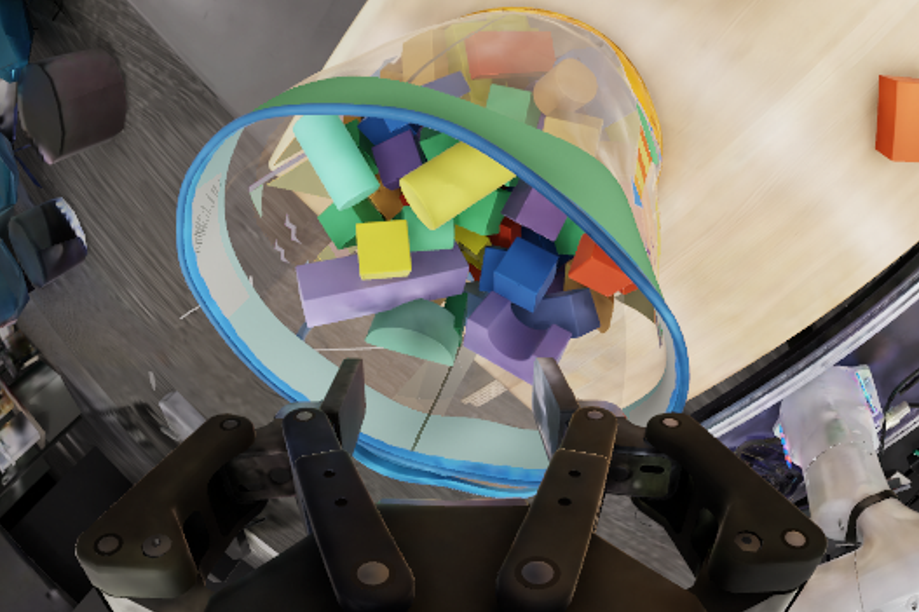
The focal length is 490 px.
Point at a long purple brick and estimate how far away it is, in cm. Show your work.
Location: (326, 279)
Opposite edges: (300, 297), (467, 263)
Size in pixels = √((467 − 300)² + (297 − 263)²) = 170 px
Actual size ≈ 13.3 cm
Depth = focal length × actual size ÷ size in pixels = 490 × 13.3 ÷ 170 = 38.3 cm
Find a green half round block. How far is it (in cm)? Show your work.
Location: (435, 326)
Opposite edges: (408, 355), (423, 298)
Size in pixels = √((423 − 408)² + (355 − 298)²) = 59 px
Actual size ≈ 4.9 cm
Depth = focal length × actual size ÷ size in pixels = 490 × 4.9 ÷ 59 = 40.7 cm
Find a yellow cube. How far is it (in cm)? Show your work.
Location: (381, 255)
Opposite edges: (381, 221), (386, 277)
Size in pixels = √((386 − 381)² + (277 − 221)²) = 56 px
Actual size ≈ 3.9 cm
Depth = focal length × actual size ÷ size in pixels = 490 × 3.9 ÷ 56 = 34.1 cm
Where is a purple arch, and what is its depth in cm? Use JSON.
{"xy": [489, 319], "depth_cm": 36.2}
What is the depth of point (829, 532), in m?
0.394
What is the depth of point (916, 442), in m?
0.538
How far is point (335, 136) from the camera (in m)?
0.341
